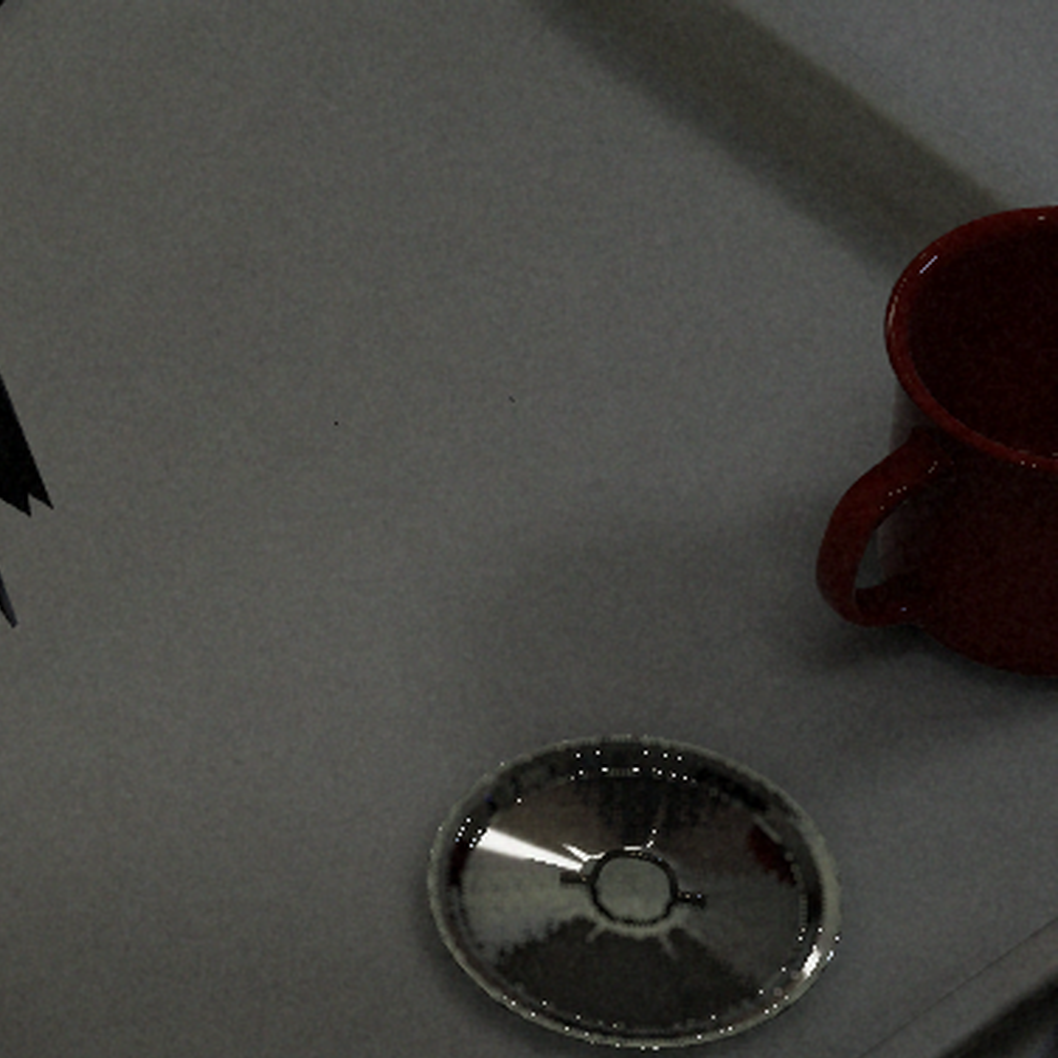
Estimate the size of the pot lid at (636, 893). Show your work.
Actual span ≈ 10.0 cm
Edges: (427, 893), (843, 893)
Span in the image = 843 − 427 = 416 px
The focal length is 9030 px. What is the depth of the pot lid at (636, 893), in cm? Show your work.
Distance = focal length × actual span / span in the image = 9030 × 10.0 / 416 = 217.1 cm
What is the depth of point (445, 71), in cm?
237.6
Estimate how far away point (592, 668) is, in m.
2.236
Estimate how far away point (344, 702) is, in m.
2.228
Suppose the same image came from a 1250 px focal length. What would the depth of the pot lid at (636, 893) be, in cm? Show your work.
Distance = focal length × actual span / span in the image = 1250 × 10.0 / 416 = 30.0 cm
